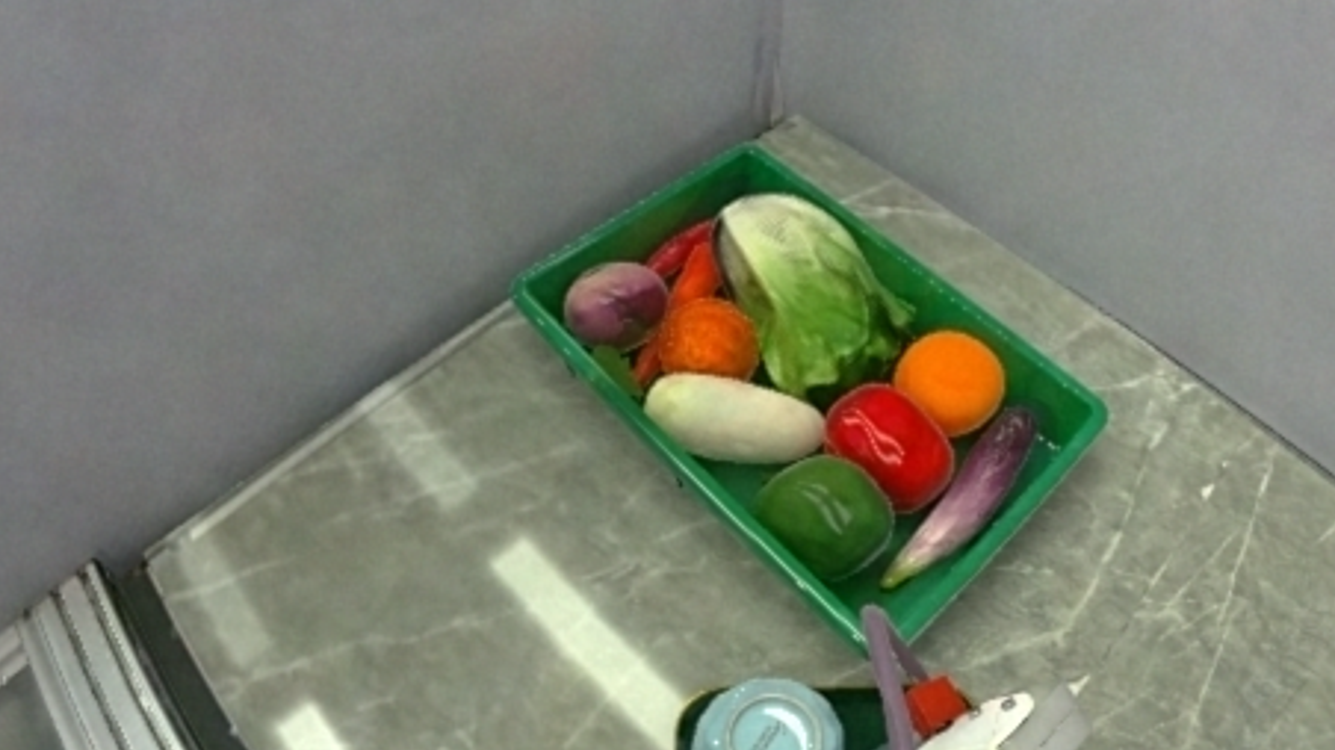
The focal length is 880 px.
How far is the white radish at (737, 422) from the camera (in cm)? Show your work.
Actual size: about 12.2 cm
Edges: (646, 400), (820, 443)
Size in pixels = sqrt((820 - 646)^2 + (443 - 400)^2) = 179 px
Distance from the camera = focal length * actual size / size in pixels = 880 * 12.2 / 179 = 60.0 cm
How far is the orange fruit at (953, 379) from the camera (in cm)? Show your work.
Actual size: about 7.4 cm
Edges: (915, 344), (992, 416)
Size in pixels = sqrt((992 - 915)^2 + (416 - 344)^2) = 105 px
Distance from the camera = focal length * actual size / size in pixels = 880 * 7.4 / 105 = 62.0 cm
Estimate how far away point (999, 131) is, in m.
0.691
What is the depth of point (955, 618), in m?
0.530
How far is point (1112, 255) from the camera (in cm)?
66.8
